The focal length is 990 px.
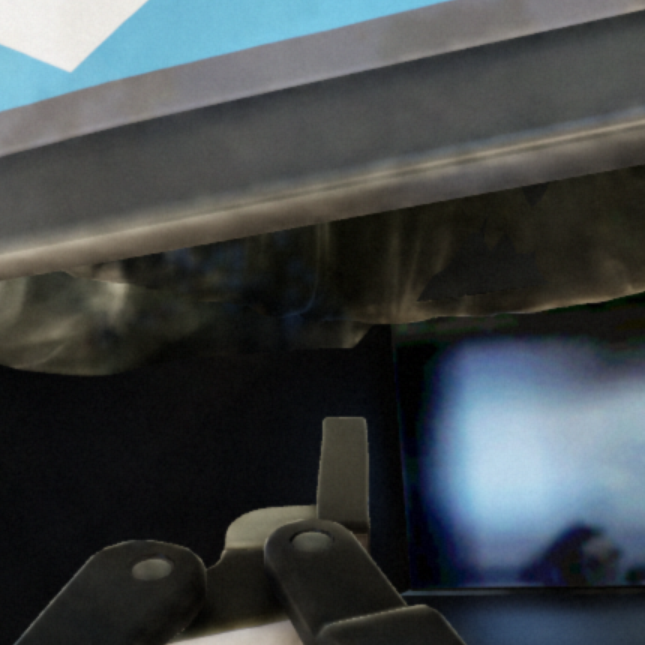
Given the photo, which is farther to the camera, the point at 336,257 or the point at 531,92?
the point at 336,257

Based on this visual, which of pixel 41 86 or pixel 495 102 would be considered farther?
pixel 41 86

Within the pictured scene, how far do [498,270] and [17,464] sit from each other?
0.27 meters

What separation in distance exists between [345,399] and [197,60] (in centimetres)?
57.0

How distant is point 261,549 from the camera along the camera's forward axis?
0.13m

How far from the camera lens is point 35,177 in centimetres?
16.0

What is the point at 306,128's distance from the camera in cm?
13.8

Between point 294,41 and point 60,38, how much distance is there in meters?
0.04

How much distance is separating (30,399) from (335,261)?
7.36 inches

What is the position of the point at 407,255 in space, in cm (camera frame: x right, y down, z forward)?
(4.8, -3.8, 56.1)

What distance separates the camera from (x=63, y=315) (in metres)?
0.39

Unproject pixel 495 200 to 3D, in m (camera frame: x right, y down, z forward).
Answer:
(0.096, -0.068, 0.544)

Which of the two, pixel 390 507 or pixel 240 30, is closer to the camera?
pixel 240 30

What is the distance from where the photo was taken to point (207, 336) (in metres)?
0.47

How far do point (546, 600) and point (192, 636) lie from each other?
62.6cm

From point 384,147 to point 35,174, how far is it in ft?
0.20

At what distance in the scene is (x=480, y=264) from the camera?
21.56 inches

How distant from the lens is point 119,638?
104 mm

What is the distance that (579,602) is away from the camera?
678 millimetres

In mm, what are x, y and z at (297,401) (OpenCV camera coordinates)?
(-16, 50, 641)

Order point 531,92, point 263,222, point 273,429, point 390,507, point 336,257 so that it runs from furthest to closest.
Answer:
point 390,507, point 273,429, point 336,257, point 263,222, point 531,92

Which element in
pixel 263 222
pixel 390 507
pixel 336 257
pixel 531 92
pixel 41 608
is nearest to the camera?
pixel 531 92

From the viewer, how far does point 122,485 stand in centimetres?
47.4
